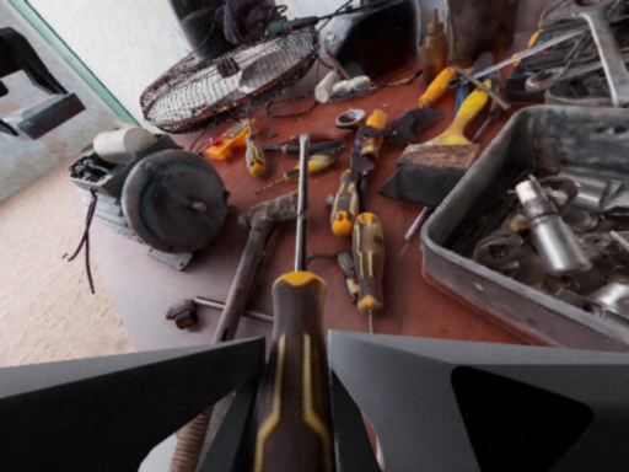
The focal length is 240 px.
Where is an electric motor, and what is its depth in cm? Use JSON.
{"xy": [184, 187], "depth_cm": 24.7}
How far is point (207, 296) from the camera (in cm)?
25.6
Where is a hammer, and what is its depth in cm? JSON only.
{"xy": [258, 214], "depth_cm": 26.8}
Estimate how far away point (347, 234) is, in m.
0.231
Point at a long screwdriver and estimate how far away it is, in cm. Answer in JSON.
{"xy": [307, 417], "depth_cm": 6.2}
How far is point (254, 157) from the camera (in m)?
0.357
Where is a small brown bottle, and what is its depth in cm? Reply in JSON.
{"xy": [434, 63], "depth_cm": 35.9}
